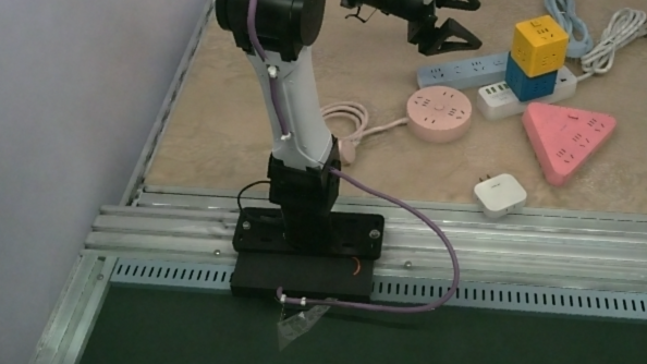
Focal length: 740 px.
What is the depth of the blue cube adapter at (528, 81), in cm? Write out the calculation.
Actual size ≈ 8.1 cm
Edges: (505, 72), (554, 91)
Size in pixels = √((554 - 505)² + (91 - 72)²) = 53 px
Depth = focal length · actual size / size in pixels = 740 · 8.1 / 53 = 113.1 cm
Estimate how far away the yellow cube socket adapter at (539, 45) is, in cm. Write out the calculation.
Actual size ≈ 9.2 cm
Edges: (511, 53), (568, 38)
Size in pixels = √((568 - 511)² + (53 - 38)²) = 59 px
Depth = focal length · actual size / size in pixels = 740 · 9.2 / 59 = 115.4 cm
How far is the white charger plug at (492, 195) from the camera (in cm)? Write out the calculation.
Actual size ≈ 6.8 cm
Edges: (477, 202), (520, 184)
Size in pixels = √((520 - 477)² + (202 - 184)²) = 47 px
Depth = focal length · actual size / size in pixels = 740 · 6.8 / 47 = 107.1 cm
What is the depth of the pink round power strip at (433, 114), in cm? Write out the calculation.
Actual size ≈ 9.9 cm
Edges: (406, 114), (470, 114)
Size in pixels = 470 - 406 = 64 px
Depth = focal length · actual size / size in pixels = 740 · 9.9 / 64 = 114.5 cm
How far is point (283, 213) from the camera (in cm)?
94.1
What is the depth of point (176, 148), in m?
1.15
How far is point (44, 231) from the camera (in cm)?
92.1
